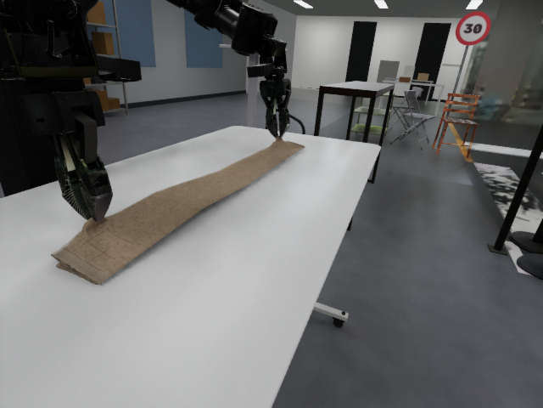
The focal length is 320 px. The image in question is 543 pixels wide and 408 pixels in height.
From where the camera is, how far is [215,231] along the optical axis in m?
0.51

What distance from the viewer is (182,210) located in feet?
1.75

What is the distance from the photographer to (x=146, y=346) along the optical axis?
306mm

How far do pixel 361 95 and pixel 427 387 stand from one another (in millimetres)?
1483

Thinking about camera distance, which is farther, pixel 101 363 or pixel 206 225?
pixel 206 225

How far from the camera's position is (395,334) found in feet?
4.49

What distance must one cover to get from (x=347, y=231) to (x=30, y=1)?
6.721 feet

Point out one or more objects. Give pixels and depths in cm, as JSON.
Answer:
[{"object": "long brown towel", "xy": [137, 223], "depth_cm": 48.6}]

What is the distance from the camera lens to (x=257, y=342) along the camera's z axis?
31.7 cm

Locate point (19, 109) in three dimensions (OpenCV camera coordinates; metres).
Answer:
(-0.737, -0.277, 0.927)

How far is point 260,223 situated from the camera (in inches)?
21.51

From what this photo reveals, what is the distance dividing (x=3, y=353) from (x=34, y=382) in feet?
0.18

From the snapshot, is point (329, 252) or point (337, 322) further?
point (337, 322)

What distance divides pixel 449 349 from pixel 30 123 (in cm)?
155.3

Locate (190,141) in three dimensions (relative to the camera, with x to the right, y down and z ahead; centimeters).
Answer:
(-26.9, -20.7, 105.0)

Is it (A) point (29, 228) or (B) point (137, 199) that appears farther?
(B) point (137, 199)

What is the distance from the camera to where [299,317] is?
1.151 ft

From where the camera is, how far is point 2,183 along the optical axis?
3.493ft
